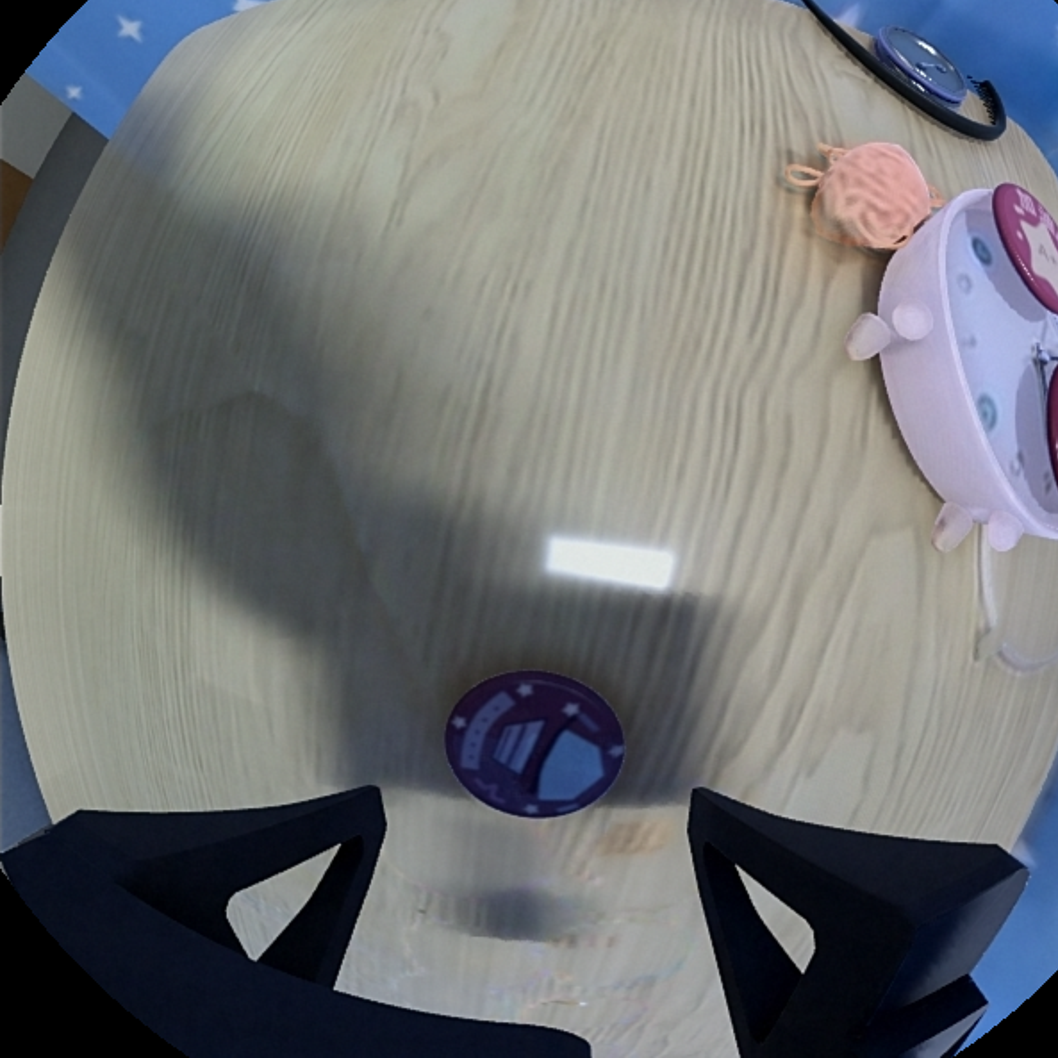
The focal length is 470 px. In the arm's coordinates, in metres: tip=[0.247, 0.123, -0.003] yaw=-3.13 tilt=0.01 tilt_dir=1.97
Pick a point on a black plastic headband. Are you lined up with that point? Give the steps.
Black plastic headband: pixel (887, 75)
Spot straight below the gripper: (538, 764)
Error right in the picture ≈ 0.160 m
Error up in the picture ≈ 0.276 m
Picture right, in the arm's axes = (cos(yaw), sin(yaw)) = (cos(-3.13), sin(-3.13)) = (-1.000, -0.012)
Picture up, in the arm's axes = (-sin(yaw), cos(yaw)) = (0.012, -1.000)
Move = error right × picture right + error up × picture up = 0.160 × (-1.000, -0.012) + 0.276 × (0.012, -1.000) = (-0.157, -0.278) m
Goal = tip + move = (0.247, 0.123) + (-0.157, -0.278) = (0.090, -0.155) m
Length of the move = √((-0.157)² + (-0.278)²) = 0.319 m
Lined up (within 0.02 m)? 0.319 ≥ 0.02, so no
